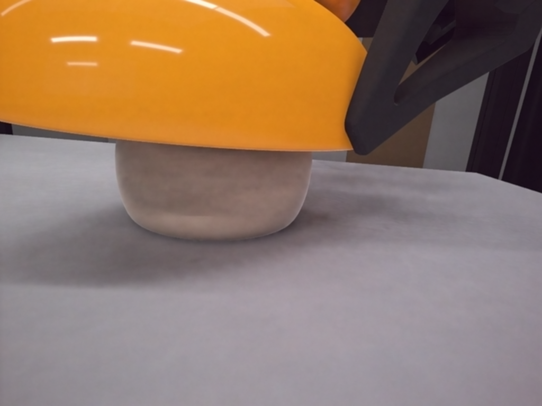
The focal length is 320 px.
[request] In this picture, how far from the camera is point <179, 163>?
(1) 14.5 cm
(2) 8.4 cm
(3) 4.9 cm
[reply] 2
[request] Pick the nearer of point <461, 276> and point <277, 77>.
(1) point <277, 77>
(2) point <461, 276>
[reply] 1
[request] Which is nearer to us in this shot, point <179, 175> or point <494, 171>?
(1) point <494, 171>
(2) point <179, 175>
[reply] 2
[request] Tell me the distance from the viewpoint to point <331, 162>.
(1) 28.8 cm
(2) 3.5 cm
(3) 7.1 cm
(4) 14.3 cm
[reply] 1
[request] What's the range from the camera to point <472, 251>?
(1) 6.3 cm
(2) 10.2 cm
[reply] 2
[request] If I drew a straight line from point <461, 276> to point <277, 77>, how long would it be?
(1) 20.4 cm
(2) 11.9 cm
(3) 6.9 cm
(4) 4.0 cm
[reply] 3
